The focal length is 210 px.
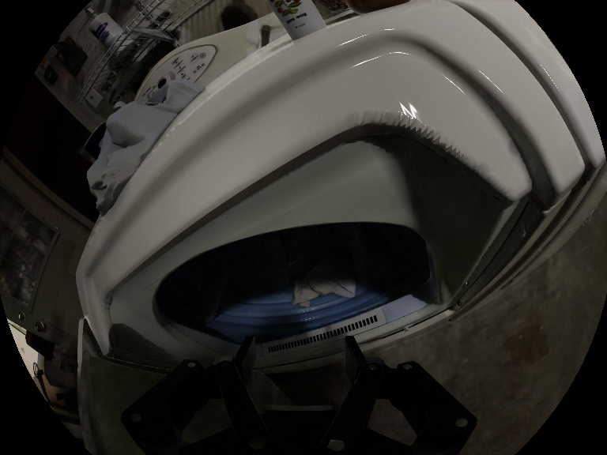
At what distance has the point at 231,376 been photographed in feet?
0.28

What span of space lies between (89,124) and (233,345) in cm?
112.8

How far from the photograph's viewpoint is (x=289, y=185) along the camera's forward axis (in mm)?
145

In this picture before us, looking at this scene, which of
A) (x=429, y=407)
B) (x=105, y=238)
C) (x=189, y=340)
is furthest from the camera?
(x=189, y=340)

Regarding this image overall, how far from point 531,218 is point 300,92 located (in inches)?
7.19

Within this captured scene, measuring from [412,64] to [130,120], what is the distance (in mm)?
345

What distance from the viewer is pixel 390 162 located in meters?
0.14

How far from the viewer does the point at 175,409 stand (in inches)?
2.51

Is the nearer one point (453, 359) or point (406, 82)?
point (406, 82)

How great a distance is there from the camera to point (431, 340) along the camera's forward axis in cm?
65.2

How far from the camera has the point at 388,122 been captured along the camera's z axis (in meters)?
0.11

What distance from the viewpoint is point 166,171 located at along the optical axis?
144 mm

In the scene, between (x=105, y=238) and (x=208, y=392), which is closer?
(x=208, y=392)

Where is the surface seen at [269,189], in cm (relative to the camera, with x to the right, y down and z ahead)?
(-2.4, -2.7, 14.5)

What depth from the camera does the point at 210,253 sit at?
629 millimetres

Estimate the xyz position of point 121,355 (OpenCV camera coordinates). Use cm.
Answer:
(-33.1, 23.2, 23.8)

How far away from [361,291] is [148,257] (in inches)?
24.62
